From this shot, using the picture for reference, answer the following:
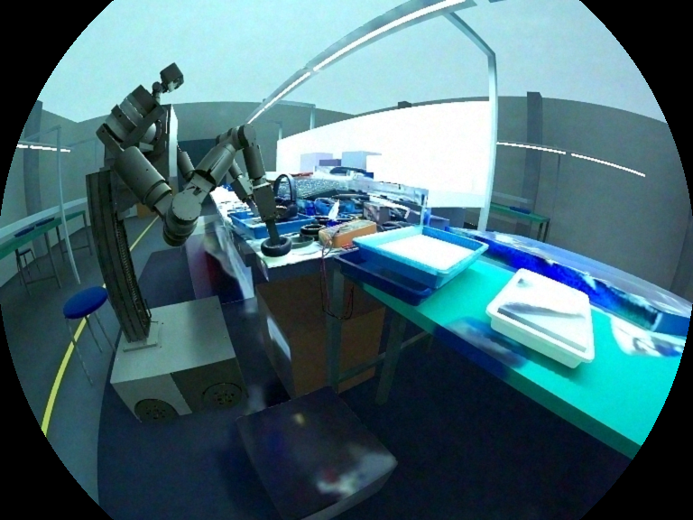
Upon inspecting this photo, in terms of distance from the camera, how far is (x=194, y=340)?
33.51 inches

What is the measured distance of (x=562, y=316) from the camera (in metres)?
0.328

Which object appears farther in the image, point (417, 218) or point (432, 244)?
point (417, 218)

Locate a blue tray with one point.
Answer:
[431,252]

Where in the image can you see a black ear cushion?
(287, 242)

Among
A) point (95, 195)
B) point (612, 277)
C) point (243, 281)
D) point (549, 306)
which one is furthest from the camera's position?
point (243, 281)

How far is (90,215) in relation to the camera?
50.8cm

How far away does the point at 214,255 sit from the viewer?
5.061 feet

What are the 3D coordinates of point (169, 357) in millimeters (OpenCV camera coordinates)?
(-714, 391, 730)

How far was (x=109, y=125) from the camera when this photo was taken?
271 mm

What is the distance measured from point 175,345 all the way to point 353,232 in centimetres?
87.5

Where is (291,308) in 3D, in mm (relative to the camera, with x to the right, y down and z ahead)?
(-221, 196, 945)

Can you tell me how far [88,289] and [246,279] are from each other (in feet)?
3.887

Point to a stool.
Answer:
(83,302)

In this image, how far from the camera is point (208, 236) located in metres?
1.479

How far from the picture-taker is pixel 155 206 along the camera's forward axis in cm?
37.8

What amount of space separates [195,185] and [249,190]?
531 mm

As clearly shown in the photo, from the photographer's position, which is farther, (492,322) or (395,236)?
(395,236)

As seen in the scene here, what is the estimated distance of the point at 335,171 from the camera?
149.8cm

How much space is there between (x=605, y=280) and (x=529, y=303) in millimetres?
470
